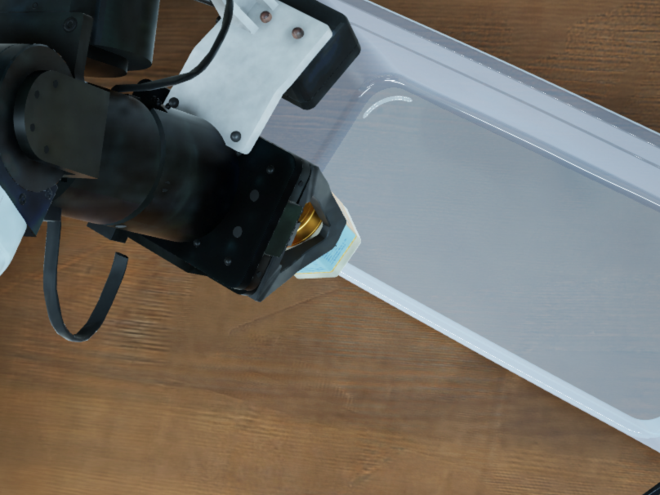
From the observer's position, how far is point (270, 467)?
1.167 m

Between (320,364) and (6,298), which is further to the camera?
(6,298)

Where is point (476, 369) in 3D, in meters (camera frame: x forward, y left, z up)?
(1.137, -0.078, -0.065)

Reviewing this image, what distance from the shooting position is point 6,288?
50.63 inches

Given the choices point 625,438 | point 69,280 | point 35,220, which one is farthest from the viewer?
point 69,280

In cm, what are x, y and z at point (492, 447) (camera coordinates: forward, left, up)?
(111.7, -8.5, -10.4)

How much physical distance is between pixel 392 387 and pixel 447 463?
0.056 meters

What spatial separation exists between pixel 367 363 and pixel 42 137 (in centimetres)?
38.5

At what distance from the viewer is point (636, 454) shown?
1083 millimetres

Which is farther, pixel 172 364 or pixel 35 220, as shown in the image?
pixel 172 364

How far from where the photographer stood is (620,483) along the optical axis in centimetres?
108.1

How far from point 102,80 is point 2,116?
513mm

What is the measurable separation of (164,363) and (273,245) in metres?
0.282

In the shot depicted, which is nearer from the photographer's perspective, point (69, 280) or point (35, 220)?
point (35, 220)

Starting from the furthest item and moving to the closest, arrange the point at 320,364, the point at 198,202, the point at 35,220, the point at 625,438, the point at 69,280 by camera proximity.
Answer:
the point at 69,280 > the point at 320,364 > the point at 625,438 > the point at 198,202 > the point at 35,220

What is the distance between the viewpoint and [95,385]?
1.234 m

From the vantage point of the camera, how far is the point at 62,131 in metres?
0.830

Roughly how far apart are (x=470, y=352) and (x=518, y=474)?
75 millimetres

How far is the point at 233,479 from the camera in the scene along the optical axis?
1.174m

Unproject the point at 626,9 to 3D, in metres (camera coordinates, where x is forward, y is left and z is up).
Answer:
(1.179, -0.163, 0.131)

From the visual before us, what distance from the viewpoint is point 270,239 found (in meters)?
0.952

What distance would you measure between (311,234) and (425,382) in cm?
15.4

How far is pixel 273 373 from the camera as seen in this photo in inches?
46.77
